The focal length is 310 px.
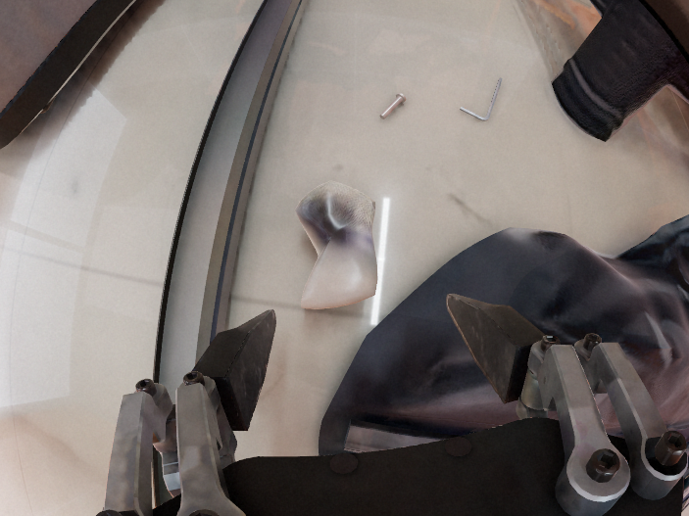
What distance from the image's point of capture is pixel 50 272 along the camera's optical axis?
0.743 feet

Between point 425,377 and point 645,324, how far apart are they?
0.140 metres

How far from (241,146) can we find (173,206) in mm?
90

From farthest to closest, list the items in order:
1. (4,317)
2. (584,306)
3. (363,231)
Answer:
(4,317), (363,231), (584,306)

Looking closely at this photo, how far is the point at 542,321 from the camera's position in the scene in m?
0.137

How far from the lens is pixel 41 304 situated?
0.721 ft

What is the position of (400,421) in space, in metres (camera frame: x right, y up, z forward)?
(0.041, -0.117, 0.197)

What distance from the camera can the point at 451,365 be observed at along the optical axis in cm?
16.5

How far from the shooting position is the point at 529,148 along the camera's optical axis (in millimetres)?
245

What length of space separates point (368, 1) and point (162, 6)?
32.6 centimetres

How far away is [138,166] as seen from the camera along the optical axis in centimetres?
24.6

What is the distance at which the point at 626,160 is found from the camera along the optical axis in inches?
9.66

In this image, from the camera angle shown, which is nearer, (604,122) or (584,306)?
(584,306)

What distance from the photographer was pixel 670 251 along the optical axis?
161 mm

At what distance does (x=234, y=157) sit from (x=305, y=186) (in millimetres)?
64

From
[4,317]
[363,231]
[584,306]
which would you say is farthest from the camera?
[4,317]

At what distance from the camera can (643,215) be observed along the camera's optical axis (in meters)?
0.232

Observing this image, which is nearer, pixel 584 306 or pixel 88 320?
pixel 584 306

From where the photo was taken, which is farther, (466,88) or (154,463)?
(466,88)

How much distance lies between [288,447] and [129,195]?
0.264 meters

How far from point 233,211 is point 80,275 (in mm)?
189

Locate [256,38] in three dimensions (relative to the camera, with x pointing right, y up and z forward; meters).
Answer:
(-0.076, 0.194, 0.216)

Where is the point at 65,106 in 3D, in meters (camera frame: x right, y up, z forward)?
(-0.402, 0.222, 0.275)
